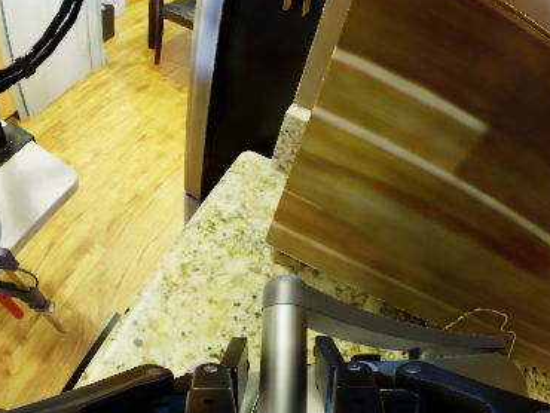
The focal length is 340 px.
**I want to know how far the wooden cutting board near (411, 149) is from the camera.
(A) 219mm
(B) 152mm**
A

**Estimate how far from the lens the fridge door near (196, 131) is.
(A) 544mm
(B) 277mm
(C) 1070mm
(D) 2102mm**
A

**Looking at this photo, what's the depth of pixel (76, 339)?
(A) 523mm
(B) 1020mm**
B

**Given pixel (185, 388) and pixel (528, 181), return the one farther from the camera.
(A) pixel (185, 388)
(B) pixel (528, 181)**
B

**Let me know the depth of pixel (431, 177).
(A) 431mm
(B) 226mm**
B

